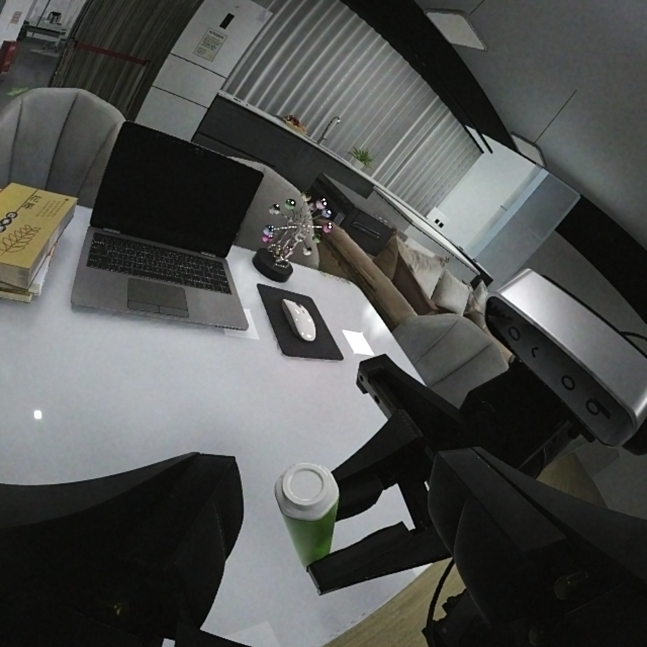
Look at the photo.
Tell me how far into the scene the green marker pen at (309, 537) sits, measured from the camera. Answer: 7.1cm
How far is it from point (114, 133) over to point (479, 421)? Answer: 93.2cm
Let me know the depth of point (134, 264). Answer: 46.2cm
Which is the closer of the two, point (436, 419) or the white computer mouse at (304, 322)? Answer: Point (436, 419)
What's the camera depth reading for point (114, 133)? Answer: 60.0cm
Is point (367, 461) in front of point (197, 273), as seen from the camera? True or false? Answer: True
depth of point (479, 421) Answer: 11.6cm
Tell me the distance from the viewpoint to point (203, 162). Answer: 50.3cm
